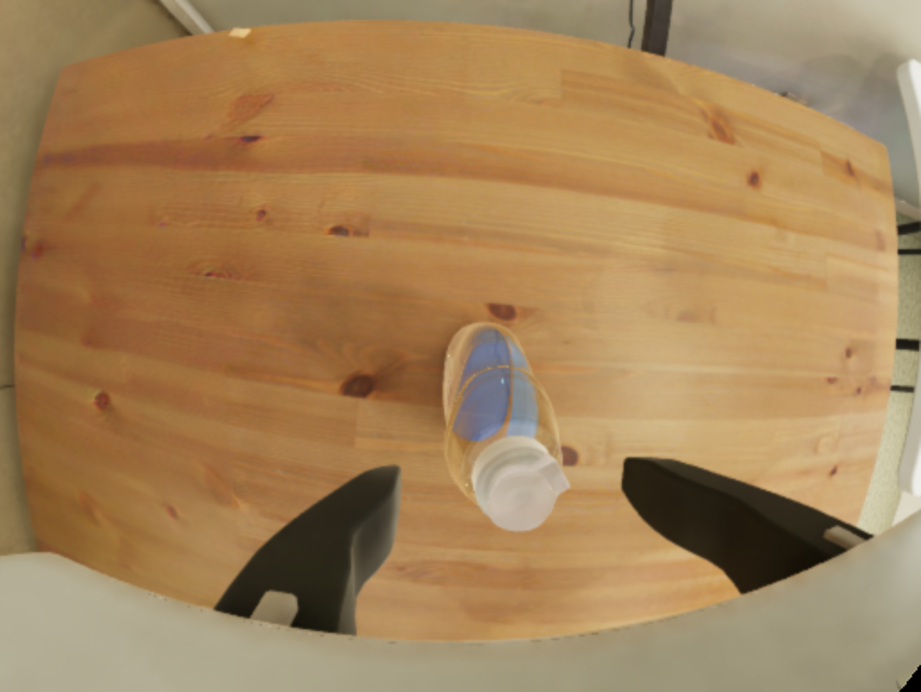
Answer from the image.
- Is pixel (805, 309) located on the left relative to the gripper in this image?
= No.
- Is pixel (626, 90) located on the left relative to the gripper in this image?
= No.
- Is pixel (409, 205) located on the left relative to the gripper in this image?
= Yes.
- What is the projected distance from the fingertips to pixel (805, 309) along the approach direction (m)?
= 0.214
